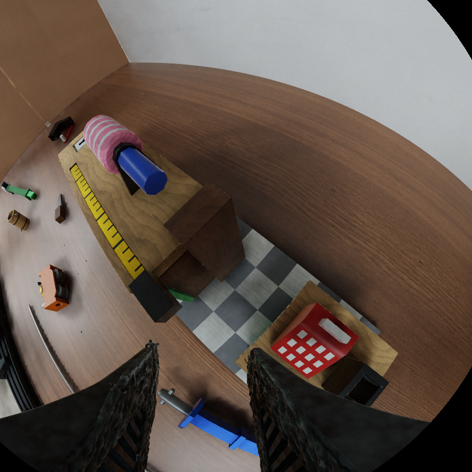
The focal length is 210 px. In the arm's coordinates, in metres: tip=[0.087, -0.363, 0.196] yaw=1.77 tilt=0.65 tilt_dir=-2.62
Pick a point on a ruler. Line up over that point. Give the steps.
Ruler: at (151, 284)
Spot straight below the gripper: (235, 335)
Offset right in the image ≈ -0.031 m
Offset up in the image ≈ 0.035 m
Image right, in the arm's axes = (cos(yaw), sin(yaw)) = (cos(1.77), sin(1.77)) = (-0.198, 0.980)
Image up, in the arm's axes = (-sin(yaw), cos(yaw)) = (-0.980, -0.198)
Move = offset right · image right + offset up · image up = -0.031 · (-0.198, 0.980) + 0.035 · (-0.980, -0.198) = (-0.028, -0.037) m
Target = tip + move = (0.087, -0.363) + (-0.028, -0.037) = (0.059, -0.400) m
Length of the move = √((-0.028)² + (-0.037)²) = 0.046 m
Lined up to begin with (within 0.02 m)? 0.046 ≥ 0.02, so no
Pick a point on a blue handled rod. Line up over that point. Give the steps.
Blue handled rod: at (153, 184)
Spot straight below the gripper: (235, 335)
Offset right in the image ≈ -0.024 m
Offset up in the image ≈ 0.082 m
Image right, in the arm's axes = (cos(yaw), sin(yaw)) = (cos(1.77), sin(1.77)) = (-0.198, 0.980)
Image up, in the arm's axes = (-sin(yaw), cos(yaw)) = (-0.980, -0.198)
Move = offset right · image right + offset up · image up = -0.024 · (-0.198, 0.980) + 0.082 · (-0.980, -0.198) = (-0.076, -0.040) m
Target = tip + move = (0.087, -0.363) + (-0.076, -0.040) = (0.011, -0.403) m
Length of the move = √((-0.076)² + (-0.040)²) = 0.086 m
Lined up to begin with (within 0.02 m)? 0.086 ≥ 0.02, so no
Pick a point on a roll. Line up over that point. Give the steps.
Roll: at (107, 133)
Spot straight below the gripper: (235, 335)
Offset right in the image ≈ -0.058 m
Offset up in the image ≈ 0.122 m
Image right, in the arm's axes = (cos(yaw), sin(yaw)) = (cos(1.77), sin(1.77)) = (-0.198, 0.980)
Image up, in the arm's axes = (-sin(yaw), cos(yaw)) = (-0.980, -0.198)
Move = offset right · image right + offset up · image up = -0.058 · (-0.198, 0.980) + 0.122 · (-0.980, -0.198) = (-0.108, -0.081) m
Target = tip + move = (0.087, -0.363) + (-0.108, -0.081) = (-0.021, -0.444) m
Length of the move = √((-0.108)² + (-0.081)²) = 0.135 m
Lined up to begin with (within 0.02 m)? 0.135 ≥ 0.02, so no
